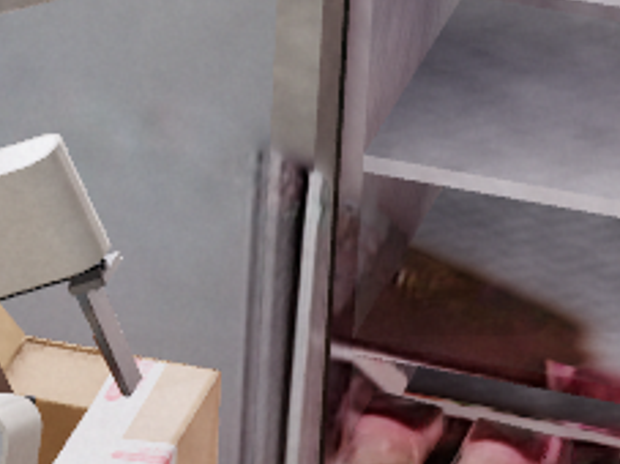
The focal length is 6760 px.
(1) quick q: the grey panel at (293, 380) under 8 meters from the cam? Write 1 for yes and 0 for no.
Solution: 1
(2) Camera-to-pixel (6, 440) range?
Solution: 4.2 meters
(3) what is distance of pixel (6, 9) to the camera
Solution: 4.4 meters
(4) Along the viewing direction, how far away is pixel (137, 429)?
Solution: 4.5 meters
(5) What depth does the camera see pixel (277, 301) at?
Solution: 5.9 meters
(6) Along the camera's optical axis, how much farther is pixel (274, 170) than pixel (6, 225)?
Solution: 1.4 meters
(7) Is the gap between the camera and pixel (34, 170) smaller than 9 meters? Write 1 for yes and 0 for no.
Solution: 1
